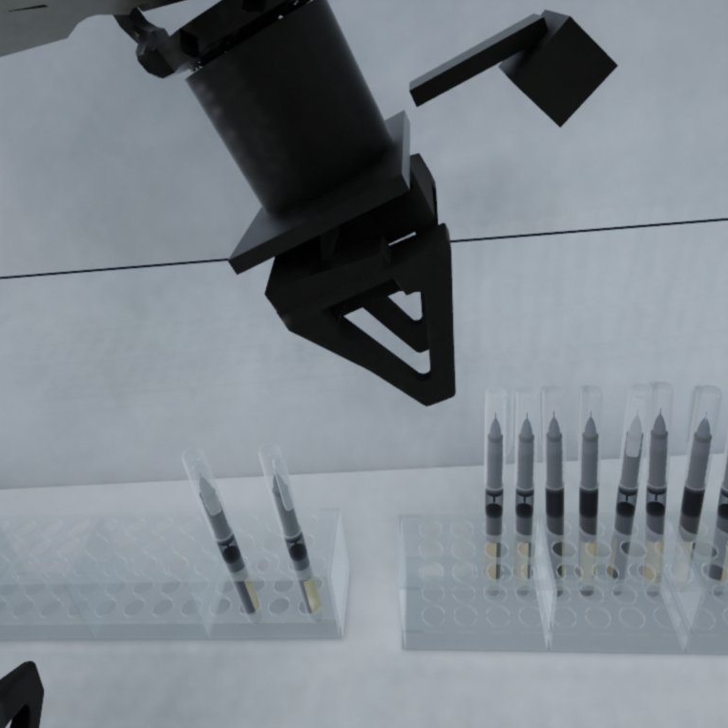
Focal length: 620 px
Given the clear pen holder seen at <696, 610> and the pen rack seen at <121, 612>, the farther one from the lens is the pen rack.
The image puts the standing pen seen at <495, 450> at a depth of 31.4 cm.
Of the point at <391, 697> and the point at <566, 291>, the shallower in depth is the point at <391, 697>.
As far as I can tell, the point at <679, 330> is 39.7 cm from the camera.
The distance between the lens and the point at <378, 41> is 30.8 cm.
